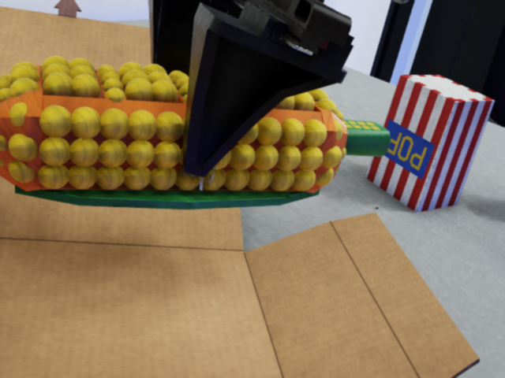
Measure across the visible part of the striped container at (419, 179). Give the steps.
True size: about 11.5 cm
Edge pixels: (405, 204), (450, 79)
Size in the image = sqrt((450 - 405)^2 + (204 - 79)^2) = 133 px
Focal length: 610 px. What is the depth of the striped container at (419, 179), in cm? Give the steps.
Depth = focal length * true size / size in the image = 610 * 11.5 / 133 = 52.7 cm
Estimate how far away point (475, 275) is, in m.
0.44
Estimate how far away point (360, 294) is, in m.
0.34
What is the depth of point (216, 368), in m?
0.31
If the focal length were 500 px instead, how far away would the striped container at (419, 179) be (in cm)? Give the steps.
Depth = focal length * true size / size in the image = 500 * 11.5 / 133 = 43.2 cm
